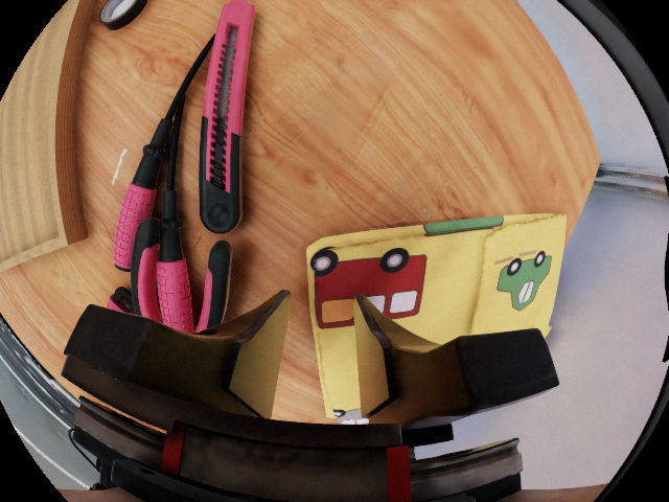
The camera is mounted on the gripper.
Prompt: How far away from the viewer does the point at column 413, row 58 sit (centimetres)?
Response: 14 centimetres

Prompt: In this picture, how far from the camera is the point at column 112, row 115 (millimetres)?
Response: 109 millimetres

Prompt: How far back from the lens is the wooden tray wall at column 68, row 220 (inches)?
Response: 4 inches

